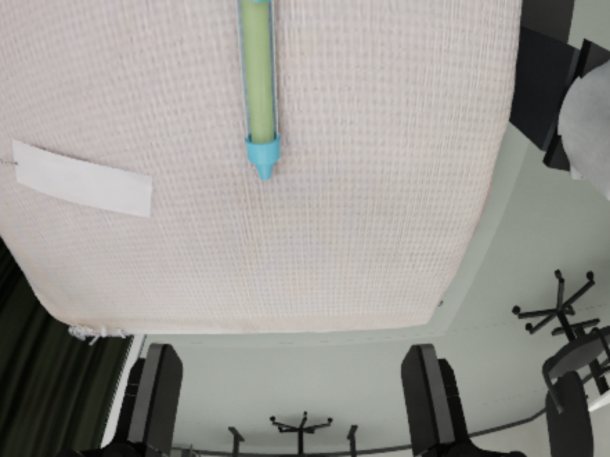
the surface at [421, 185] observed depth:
37.9 centimeters.
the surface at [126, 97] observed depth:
29.2 centimeters.
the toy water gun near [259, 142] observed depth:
30.4 centimeters.
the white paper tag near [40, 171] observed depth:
33.1 centimeters.
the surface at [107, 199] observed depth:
36.9 centimeters.
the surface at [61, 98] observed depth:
28.0 centimeters.
